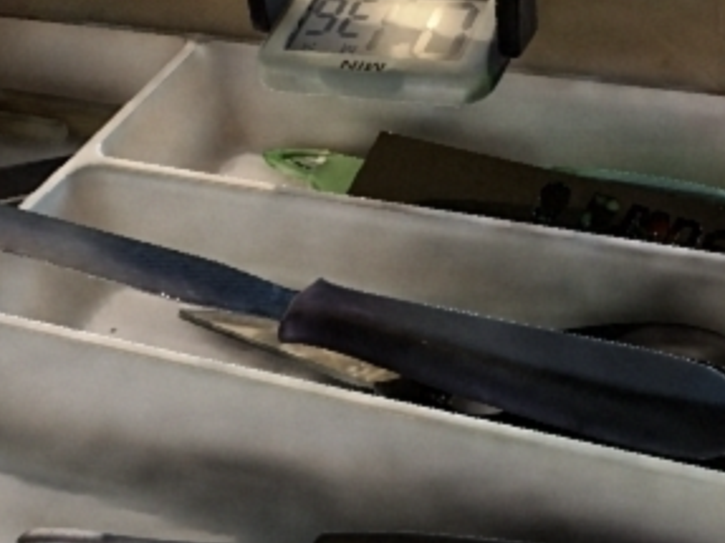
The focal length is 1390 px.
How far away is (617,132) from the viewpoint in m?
0.52

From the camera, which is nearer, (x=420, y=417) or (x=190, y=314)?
(x=420, y=417)

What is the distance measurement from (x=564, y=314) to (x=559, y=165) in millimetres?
101

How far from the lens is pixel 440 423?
37.2cm

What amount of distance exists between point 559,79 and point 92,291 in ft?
0.62

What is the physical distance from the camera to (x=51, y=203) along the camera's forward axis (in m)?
0.49

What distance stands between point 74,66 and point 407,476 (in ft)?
0.98

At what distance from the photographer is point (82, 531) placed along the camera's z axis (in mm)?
394

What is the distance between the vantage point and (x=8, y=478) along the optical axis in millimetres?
433

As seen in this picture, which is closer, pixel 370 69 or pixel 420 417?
pixel 420 417

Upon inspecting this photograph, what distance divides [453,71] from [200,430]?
136mm

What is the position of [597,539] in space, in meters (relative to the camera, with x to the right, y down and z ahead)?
(0.061, 0.069, 0.370)

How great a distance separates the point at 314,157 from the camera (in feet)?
1.84

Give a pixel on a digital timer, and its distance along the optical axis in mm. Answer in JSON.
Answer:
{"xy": [395, 59], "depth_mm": 448}

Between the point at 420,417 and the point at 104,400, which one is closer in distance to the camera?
the point at 420,417

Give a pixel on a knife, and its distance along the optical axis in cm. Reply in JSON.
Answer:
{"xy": [531, 380], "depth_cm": 39.6}

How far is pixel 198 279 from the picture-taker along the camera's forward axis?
0.44m

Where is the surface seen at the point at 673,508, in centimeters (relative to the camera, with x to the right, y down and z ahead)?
(7.7, 5.9, 35.4)

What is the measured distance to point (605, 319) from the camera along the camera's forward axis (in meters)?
0.45
